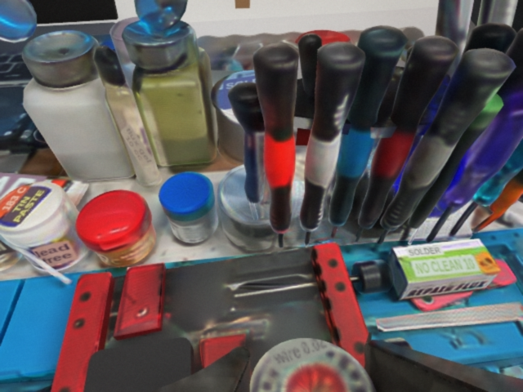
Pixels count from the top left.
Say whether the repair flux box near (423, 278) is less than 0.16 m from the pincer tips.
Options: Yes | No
Yes
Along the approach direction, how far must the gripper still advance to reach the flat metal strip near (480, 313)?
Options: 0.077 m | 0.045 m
0.077 m
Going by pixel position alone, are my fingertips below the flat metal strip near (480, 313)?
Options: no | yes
yes
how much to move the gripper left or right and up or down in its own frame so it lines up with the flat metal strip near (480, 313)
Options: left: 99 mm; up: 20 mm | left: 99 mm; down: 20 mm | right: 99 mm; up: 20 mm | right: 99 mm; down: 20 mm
right: 99 mm; down: 20 mm
